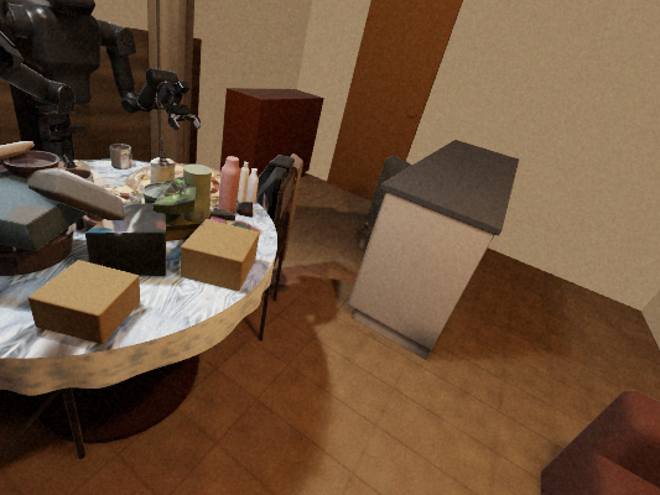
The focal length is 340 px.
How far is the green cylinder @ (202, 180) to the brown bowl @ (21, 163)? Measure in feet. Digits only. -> 1.5
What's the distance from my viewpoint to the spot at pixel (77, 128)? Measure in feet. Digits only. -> 4.2
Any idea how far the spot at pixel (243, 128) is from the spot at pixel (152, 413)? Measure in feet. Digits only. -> 7.9
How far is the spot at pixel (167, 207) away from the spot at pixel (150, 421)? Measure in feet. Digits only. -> 3.0
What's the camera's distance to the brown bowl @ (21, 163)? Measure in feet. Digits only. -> 2.7
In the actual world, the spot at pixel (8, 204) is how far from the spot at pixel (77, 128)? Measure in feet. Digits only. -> 2.5
